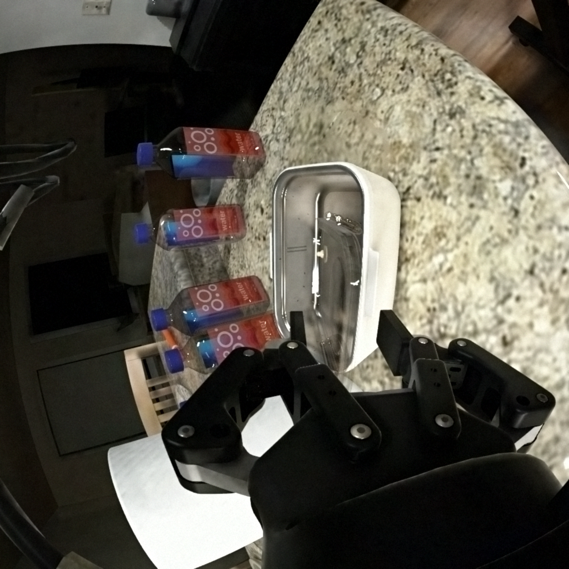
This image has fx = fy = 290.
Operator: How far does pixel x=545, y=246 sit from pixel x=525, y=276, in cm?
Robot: 2.7 cm
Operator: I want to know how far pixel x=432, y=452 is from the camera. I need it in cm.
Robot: 6.6 cm
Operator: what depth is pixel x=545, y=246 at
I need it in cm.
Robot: 14.5 cm
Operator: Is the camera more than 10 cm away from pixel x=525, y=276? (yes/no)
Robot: Yes
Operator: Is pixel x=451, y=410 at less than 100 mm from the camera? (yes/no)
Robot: Yes
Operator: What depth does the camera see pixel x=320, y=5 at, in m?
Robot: 0.243 m
